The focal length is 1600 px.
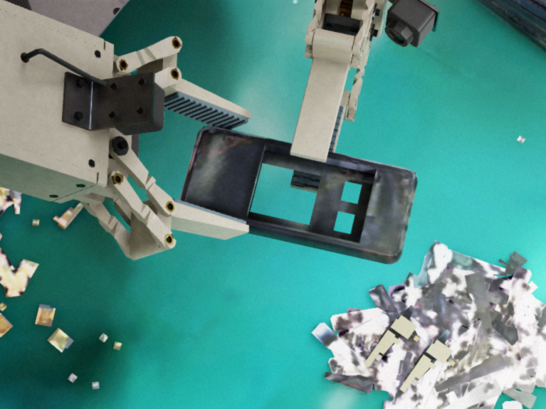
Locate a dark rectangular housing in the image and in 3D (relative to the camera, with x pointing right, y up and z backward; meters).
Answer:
[218,156], at (-0.031, 0.027, -0.918)

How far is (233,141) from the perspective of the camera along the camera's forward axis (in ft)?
3.02

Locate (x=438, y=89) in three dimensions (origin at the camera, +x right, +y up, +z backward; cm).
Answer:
(11.8, 8.2, -114.0)

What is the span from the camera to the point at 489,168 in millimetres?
1120

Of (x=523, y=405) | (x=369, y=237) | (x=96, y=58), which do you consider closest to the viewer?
(x=96, y=58)

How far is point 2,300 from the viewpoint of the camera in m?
1.09

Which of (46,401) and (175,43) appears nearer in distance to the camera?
(175,43)

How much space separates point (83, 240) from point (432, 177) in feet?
0.81

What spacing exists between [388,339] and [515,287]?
0.10 metres

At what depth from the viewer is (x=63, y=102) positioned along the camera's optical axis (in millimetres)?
810

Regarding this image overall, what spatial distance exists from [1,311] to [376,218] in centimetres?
31.3

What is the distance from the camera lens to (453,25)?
1.16m

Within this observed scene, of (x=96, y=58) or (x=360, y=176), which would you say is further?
(x=360, y=176)

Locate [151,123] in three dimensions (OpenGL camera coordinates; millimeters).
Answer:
(-61, 41, -813)

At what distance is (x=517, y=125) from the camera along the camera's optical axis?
3.708ft

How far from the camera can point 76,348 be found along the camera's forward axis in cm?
108.1

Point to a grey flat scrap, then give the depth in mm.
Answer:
(479, 296), 1084 mm

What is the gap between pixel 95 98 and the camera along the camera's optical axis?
82.1 centimetres

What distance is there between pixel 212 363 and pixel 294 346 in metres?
0.06
